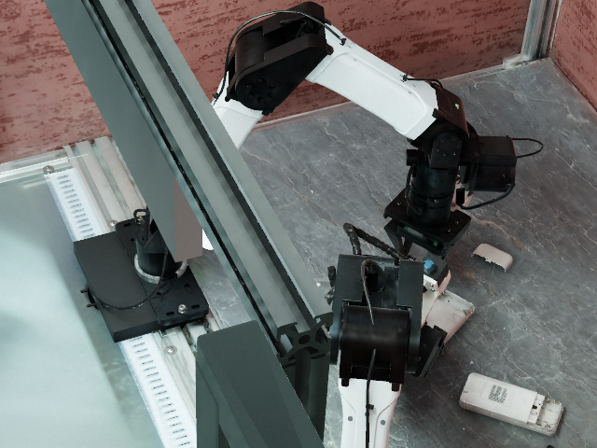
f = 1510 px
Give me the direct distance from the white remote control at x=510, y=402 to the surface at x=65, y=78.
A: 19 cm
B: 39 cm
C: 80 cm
C
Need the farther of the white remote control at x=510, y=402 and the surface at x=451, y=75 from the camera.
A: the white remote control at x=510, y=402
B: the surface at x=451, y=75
B
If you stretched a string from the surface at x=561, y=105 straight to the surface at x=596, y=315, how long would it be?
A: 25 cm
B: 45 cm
B
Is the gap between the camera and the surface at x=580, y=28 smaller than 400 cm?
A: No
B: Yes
B
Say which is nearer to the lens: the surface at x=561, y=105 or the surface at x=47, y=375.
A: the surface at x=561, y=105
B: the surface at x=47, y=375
B
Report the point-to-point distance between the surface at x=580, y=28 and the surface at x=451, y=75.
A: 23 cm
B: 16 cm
A
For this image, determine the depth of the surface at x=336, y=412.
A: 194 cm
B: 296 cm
A
